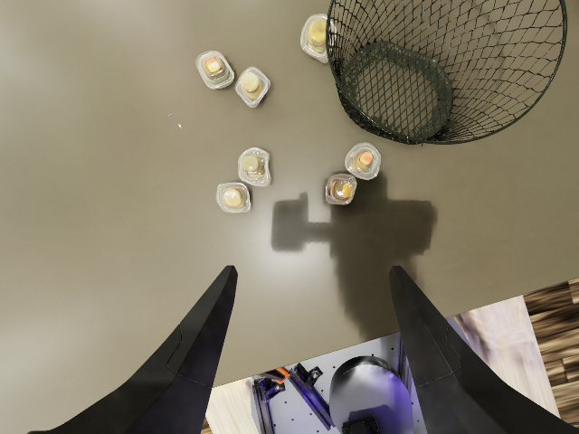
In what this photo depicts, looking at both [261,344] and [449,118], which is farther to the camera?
[261,344]

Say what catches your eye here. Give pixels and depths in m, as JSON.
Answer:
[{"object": "black mesh basket", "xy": [417, 55], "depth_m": 0.262}]

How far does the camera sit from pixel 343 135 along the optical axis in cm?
28.9

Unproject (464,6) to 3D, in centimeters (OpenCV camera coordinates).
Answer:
(22.5, -26.9, 25.2)

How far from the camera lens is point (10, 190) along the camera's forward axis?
1.206 ft

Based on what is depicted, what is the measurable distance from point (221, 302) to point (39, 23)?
491mm

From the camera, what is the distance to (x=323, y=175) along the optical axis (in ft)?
0.976

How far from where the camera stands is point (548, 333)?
1.075 meters

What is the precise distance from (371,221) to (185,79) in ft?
1.060

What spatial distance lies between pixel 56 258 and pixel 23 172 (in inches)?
5.23

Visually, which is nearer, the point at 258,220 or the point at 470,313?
the point at 258,220

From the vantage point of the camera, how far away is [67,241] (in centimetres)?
36.2

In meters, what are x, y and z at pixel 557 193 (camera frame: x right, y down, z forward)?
(0.363, -0.032, 0.253)

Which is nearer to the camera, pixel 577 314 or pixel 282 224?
pixel 282 224

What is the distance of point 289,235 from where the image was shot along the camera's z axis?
12.28 inches

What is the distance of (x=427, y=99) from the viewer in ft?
0.880

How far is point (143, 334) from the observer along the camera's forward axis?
35.9 centimetres

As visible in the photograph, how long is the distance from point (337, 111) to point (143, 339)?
0.443 meters
